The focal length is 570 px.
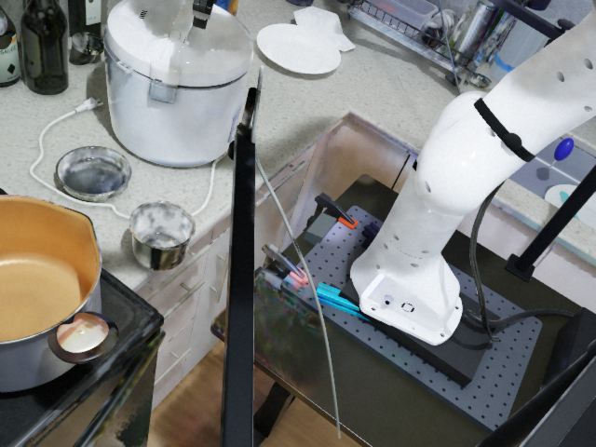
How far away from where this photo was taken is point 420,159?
2.634ft

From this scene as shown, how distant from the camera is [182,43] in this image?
37.96 inches

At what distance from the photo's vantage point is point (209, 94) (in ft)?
3.327

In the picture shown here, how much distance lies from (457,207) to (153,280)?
23.73 inches

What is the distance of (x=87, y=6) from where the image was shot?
1268 millimetres

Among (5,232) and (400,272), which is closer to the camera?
(5,232)

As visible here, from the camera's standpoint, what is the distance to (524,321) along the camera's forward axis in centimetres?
115.1

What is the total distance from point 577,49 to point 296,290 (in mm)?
612

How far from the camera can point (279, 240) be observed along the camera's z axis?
174.5cm

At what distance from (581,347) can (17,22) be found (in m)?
1.300

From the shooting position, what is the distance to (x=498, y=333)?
111.2cm

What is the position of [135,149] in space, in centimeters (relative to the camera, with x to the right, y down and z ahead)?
(-31.8, -14.5, 111.0)

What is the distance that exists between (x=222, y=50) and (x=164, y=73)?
0.117m

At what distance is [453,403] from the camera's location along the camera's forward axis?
98.0 cm

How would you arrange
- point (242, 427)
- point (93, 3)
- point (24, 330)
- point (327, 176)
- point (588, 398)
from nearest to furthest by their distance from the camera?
point (242, 427) → point (588, 398) → point (24, 330) → point (93, 3) → point (327, 176)

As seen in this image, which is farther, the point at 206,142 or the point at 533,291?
the point at 533,291

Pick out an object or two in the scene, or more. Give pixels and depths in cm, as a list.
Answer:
- white plate (301, 58): 153.1 cm
- blue oval-headed stick (563, 152): 148.5 cm
- bottle (53, 72): 115.3 cm
- dish rack (438, 49): 170.8 cm
- shallow metal dish (85, 169): 107.8 cm
- small metal bowl (161, 245): 100.3 cm

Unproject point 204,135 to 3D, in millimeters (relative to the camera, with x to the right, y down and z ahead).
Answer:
(-179, -168, 1084)
